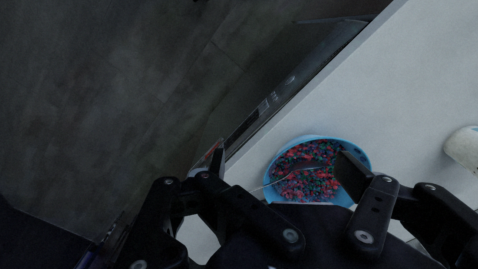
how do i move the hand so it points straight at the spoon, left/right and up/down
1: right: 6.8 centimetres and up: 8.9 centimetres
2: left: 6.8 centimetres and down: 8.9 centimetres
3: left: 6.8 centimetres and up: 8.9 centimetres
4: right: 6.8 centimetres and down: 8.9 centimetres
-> 4
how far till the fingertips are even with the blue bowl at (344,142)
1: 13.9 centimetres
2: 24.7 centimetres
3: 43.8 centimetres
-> 1
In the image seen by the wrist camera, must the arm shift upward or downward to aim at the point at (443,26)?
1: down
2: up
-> 2
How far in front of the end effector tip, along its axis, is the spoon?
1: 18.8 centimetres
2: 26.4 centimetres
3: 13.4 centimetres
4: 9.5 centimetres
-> 3
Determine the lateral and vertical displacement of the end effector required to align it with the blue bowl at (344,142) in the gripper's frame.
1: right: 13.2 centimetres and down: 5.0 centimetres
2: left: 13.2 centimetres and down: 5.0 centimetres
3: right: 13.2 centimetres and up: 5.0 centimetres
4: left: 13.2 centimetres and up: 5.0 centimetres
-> 1
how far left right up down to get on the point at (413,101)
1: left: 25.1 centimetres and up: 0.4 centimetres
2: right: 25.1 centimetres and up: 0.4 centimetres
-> 2
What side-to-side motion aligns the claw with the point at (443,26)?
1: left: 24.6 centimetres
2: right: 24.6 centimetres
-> 2
